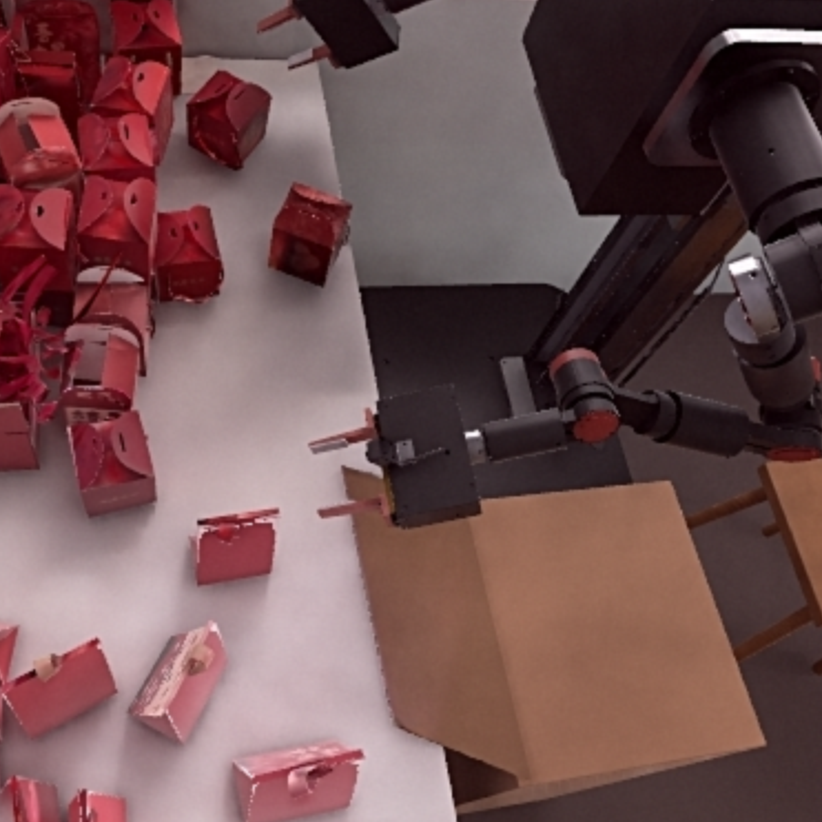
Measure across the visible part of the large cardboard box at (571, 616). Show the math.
True span ≈ 36.8 cm
Endpoints: (542, 494), (611, 781)
Span in pixels = sqrt((611 - 542)^2 + (781 - 494)^2) = 295 px
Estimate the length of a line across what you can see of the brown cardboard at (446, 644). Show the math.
True span ≈ 15.5 cm
Endpoints: (379, 661), (495, 633)
Span in pixels = sqrt((495 - 379)^2 + (661 - 633)^2) = 119 px
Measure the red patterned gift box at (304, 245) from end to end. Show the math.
True span ≈ 12.8 cm
Endpoints: (293, 276), (325, 193)
Span in pixels = sqrt((325 - 293)^2 + (276 - 193)^2) = 89 px
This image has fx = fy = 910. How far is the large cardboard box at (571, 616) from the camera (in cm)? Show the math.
Distance = focal length * true span / span in pixels = 910 * 36.8 / 295 = 113.5 cm
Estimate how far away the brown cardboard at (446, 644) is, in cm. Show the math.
Distance = focal length * true span / span in pixels = 910 * 15.5 / 119 = 118.5 cm
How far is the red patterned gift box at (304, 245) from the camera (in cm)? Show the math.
Distance = focal length * true span / span in pixels = 910 * 12.8 / 89 = 130.9 cm
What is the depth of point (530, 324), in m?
1.89
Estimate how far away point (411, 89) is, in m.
1.64
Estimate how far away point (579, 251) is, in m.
2.17
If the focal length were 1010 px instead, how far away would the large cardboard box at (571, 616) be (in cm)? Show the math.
Distance = focal length * true span / span in pixels = 1010 * 36.8 / 295 = 126.0 cm
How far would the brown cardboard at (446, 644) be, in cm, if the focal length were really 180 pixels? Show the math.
Distance = focal length * true span / span in pixels = 180 * 15.5 / 119 = 23.4 cm
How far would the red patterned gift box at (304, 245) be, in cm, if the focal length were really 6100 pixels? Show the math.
Distance = focal length * true span / span in pixels = 6100 * 12.8 / 89 = 877.3 cm
